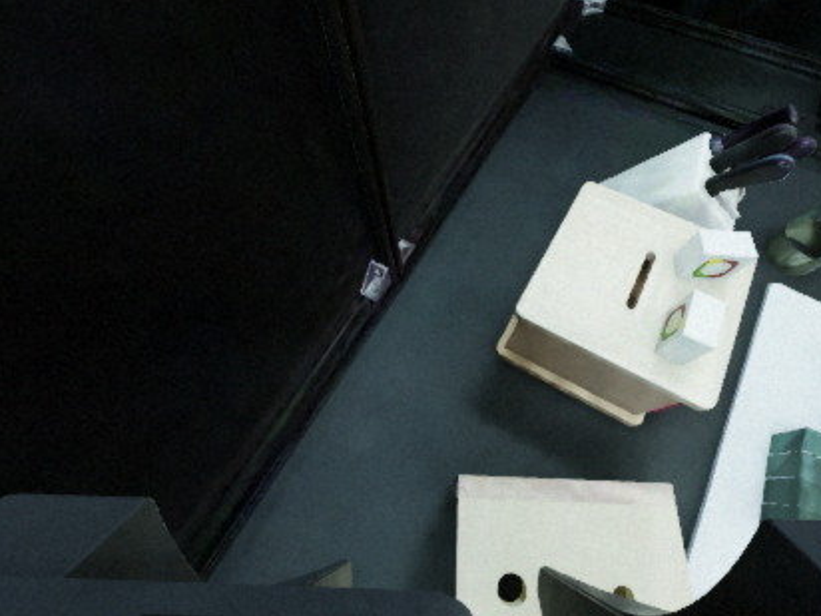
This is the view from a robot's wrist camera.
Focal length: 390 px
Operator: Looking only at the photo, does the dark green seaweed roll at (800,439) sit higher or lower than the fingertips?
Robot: In the photo, the dark green seaweed roll at (800,439) appears higher than the fingertips.
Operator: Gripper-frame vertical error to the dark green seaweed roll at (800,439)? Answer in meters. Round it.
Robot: Move the gripper 0.06 m down.
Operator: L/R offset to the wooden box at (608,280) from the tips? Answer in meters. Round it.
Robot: Looks like 0.12 m right.
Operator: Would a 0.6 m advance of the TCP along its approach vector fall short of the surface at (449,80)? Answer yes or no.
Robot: no
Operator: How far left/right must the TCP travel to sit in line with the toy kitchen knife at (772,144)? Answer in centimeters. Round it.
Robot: Around 25 cm right.
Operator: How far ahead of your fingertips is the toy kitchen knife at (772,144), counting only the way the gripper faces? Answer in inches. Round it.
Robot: 8 in from the fingertips.
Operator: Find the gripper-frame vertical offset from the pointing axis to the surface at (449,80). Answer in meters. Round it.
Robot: Shift 0.23 m up.
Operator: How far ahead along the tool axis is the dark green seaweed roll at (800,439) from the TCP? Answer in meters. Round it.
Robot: Estimated 0.17 m.
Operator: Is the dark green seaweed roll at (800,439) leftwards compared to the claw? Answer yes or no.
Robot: no
